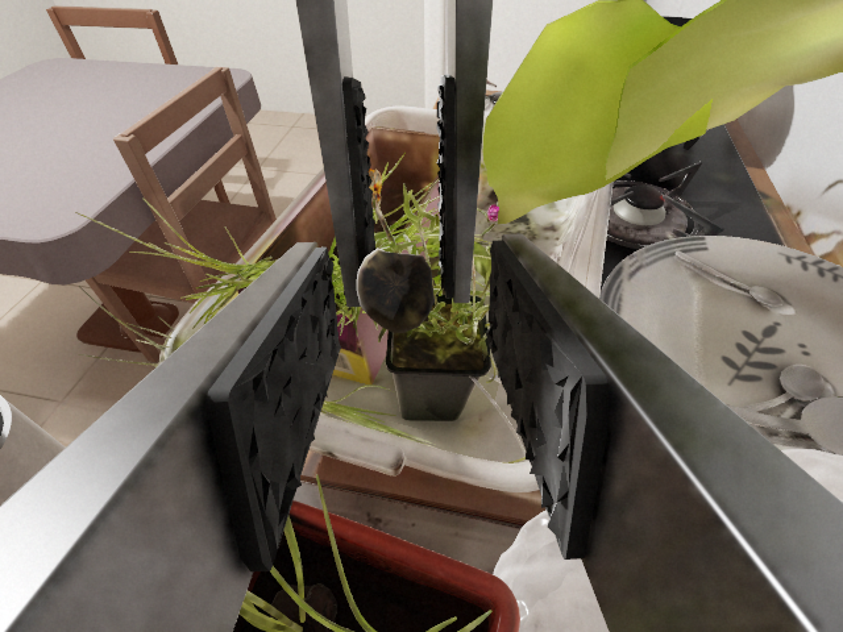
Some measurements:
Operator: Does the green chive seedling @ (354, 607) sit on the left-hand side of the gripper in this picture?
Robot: Yes
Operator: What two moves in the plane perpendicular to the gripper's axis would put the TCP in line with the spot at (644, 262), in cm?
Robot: 21.4 centimeters right / 8.9 centimeters down
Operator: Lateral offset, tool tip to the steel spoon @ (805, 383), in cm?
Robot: 29.5 centimeters right
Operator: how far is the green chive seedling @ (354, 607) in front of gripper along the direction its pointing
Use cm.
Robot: 3.8 centimeters
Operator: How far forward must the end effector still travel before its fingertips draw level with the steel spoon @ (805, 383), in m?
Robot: 0.208 meters
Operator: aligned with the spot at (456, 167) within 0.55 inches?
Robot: No
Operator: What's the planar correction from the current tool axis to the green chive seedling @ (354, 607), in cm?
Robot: 2.4 centimeters left / 14.6 centimeters down
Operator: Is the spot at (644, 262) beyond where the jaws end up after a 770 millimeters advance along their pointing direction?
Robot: No
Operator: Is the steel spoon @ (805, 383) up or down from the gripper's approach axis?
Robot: Down
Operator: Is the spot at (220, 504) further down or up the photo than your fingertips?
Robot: Down
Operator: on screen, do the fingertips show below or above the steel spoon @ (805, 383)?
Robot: Above
